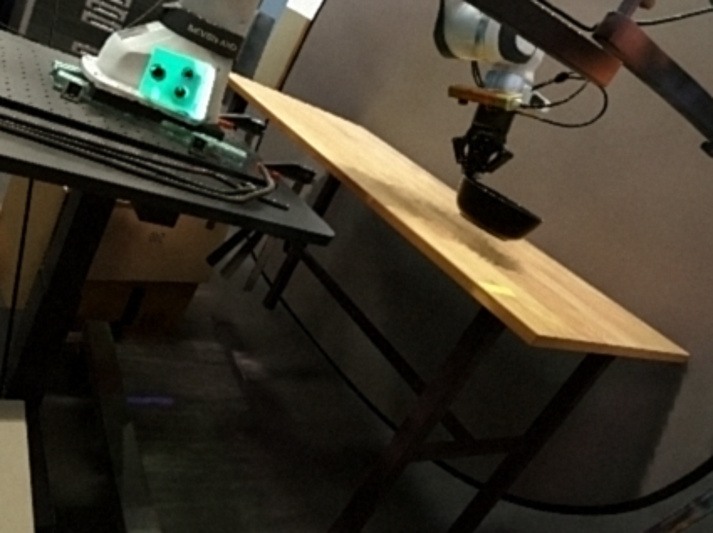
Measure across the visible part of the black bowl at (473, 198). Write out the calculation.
Real size ≈ 15.0 cm
Edges: (457, 192), (529, 233)
Size in pixels = √((529 - 457)² + (233 - 192)²) = 83 px
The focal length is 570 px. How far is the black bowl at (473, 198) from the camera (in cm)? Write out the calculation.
Distance = focal length × real size / size in pixels = 570 × 15.0 / 83 = 103.0 cm
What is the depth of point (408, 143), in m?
1.843
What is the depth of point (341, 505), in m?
1.404
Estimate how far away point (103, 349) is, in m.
1.351
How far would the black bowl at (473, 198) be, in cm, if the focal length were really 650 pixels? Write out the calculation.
Distance = focal length × real size / size in pixels = 650 × 15.0 / 83 = 117.5 cm
